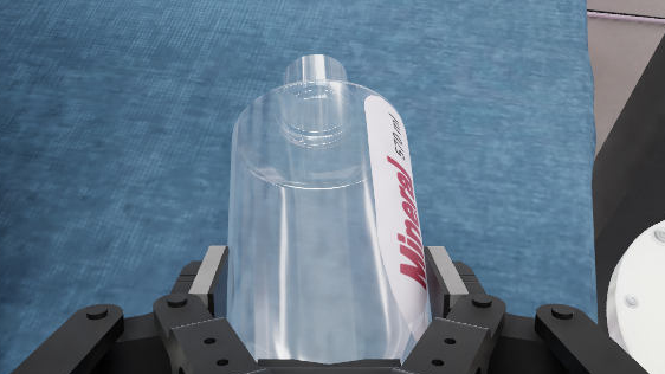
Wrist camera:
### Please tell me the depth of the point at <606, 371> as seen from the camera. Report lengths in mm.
From the lens, the point at <606, 371> is about 133 millimeters away.

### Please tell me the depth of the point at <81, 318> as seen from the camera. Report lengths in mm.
From the lens, the point at <81, 318> is about 153 millimeters away.

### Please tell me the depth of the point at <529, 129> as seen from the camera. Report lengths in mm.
From the lens, the point at <529, 129> is about 334 millimeters away.

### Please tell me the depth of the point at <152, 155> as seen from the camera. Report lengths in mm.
From the lens, the point at <152, 155> is about 321 millimeters away.

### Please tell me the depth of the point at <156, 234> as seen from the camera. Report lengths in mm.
From the lens, the point at <156, 234> is about 294 millimeters away.

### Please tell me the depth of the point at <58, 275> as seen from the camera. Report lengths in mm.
From the lens, the point at <58, 275> is about 281 millimeters away.

